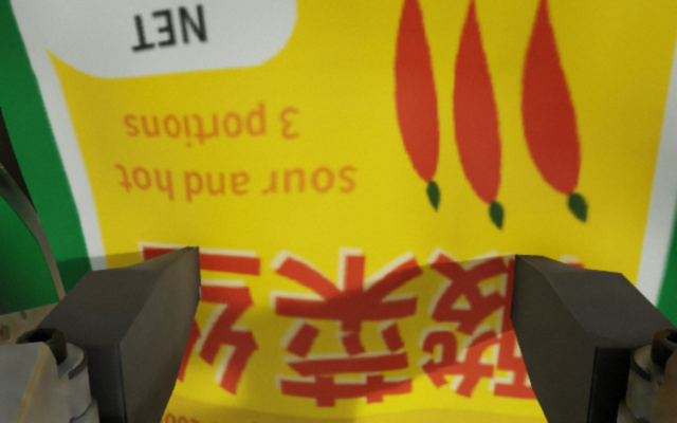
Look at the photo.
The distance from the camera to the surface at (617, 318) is 9.4 cm.
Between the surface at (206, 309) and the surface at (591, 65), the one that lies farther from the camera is the surface at (206, 309).
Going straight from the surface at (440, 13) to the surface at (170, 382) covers 7.6 cm.
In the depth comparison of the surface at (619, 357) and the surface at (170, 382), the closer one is the surface at (619, 357).
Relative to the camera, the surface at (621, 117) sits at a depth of 12.2 cm.
